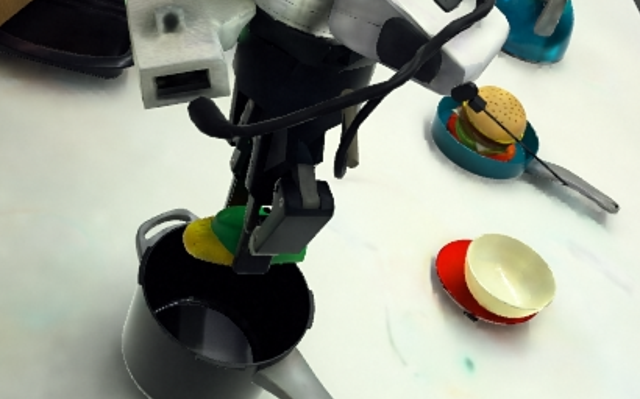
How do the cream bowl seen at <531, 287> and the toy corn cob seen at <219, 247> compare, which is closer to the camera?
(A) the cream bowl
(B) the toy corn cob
B
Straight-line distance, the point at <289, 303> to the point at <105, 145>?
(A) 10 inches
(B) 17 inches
A
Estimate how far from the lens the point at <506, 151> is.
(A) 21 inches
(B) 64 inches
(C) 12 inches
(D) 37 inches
D
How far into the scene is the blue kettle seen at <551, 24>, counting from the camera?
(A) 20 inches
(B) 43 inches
B
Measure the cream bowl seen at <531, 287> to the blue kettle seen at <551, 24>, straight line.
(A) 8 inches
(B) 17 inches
B
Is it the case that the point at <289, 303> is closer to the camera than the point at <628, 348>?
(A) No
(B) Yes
B
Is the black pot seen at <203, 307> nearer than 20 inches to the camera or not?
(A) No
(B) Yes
A
